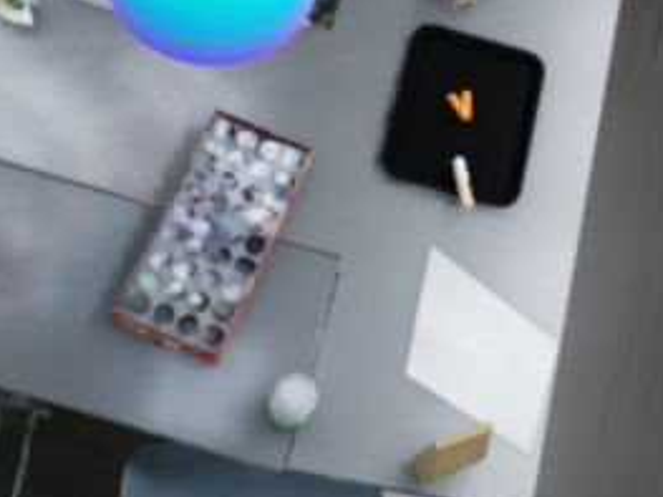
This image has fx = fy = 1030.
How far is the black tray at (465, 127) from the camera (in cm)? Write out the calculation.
True span: about 25.5 cm
Edges: (396, 102), (531, 137)
Apparent span = sqrt((531 - 396)^2 + (137 - 102)^2) = 139 px
Depth = focal length * true span / apparent span = 1030 * 25.5 / 139 = 189.0 cm
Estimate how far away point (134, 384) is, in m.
1.685
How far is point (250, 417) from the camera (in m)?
1.684
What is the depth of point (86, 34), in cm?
188.5
